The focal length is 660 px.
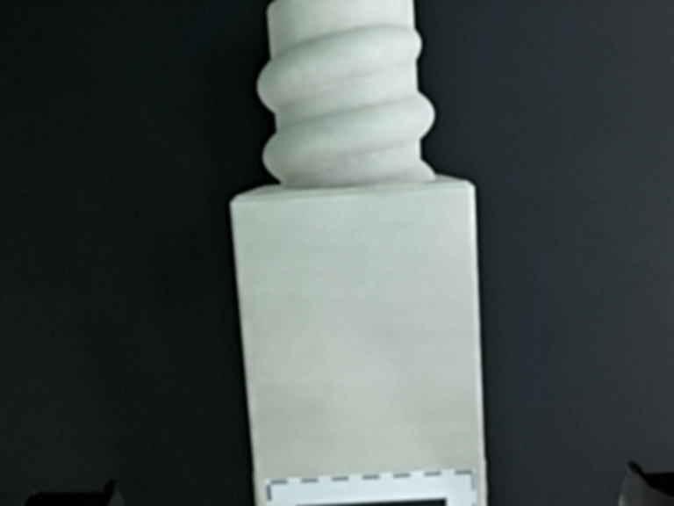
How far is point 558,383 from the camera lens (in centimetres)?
11.5

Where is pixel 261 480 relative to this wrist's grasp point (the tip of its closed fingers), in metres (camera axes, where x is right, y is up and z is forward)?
(-0.015, 0.005, 0.007)

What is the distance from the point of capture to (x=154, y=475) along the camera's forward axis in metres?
0.119

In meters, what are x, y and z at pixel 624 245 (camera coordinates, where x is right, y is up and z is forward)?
(0.048, 0.001, 0.112)

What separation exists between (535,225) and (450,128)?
0.071 ft

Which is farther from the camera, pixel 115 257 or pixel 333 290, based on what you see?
pixel 115 257

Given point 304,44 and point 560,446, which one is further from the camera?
point 560,446

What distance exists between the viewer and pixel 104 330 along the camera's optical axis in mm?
116

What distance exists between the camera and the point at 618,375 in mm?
115

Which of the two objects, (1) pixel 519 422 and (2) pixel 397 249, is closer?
(2) pixel 397 249

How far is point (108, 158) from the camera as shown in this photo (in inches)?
4.38

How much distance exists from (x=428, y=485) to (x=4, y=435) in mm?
79

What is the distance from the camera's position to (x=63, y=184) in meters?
0.112

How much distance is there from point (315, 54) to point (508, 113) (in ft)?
0.135

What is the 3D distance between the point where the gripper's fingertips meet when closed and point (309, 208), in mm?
41

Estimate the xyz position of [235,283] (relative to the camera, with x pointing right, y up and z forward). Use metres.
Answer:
(-0.017, -0.005, 0.114)

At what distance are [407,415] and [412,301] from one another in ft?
0.049

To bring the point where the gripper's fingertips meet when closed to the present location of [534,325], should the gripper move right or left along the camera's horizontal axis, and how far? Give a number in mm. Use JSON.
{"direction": "right", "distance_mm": 29}

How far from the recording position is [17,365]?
0.117m

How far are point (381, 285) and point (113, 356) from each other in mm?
58

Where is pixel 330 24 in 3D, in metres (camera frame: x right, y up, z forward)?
(-0.001, 0.029, 0.083)

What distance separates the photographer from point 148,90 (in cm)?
10.9

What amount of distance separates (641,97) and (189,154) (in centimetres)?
7.5

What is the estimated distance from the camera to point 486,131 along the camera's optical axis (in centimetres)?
10.9
